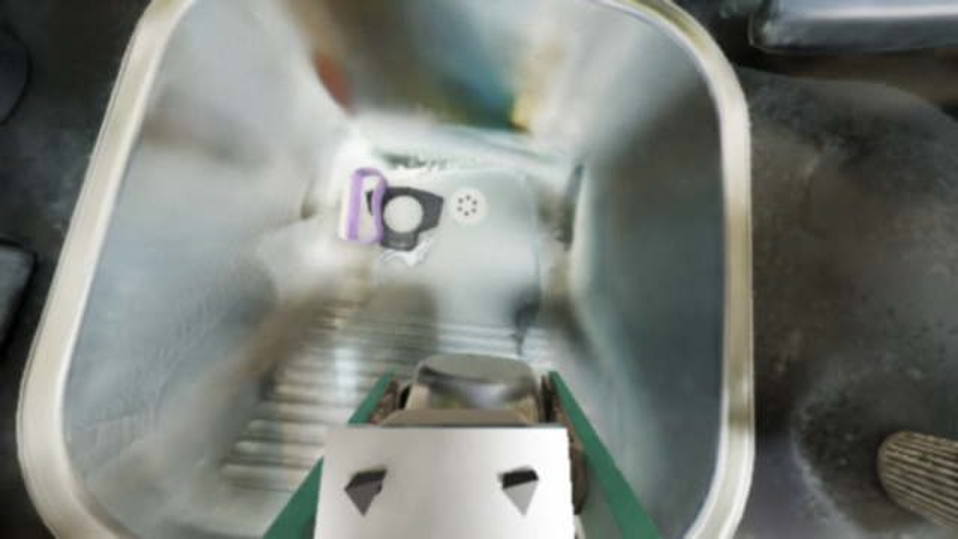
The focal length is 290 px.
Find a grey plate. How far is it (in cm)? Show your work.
Pixel: (410, 240)
Edges: (406, 250), (413, 188)
Size in pixels = √((413 - 406)² + (250 - 188)²) = 62 px
Physical size ≈ 8.4 cm
Distance from the camera = focal length × physical size / size in pixels = 290 × 8.4 / 62 = 39.3 cm
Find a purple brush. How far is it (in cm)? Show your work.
Pixel: (349, 207)
Edges: (342, 204), (380, 207)
Size in pixels = √((380 - 342)² + (207 - 204)²) = 38 px
Physical size ≈ 4.8 cm
Distance from the camera = focal length × physical size / size in pixels = 290 × 4.8 / 38 = 36.6 cm
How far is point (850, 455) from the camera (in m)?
0.19
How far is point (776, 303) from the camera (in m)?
0.20
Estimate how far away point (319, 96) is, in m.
0.33
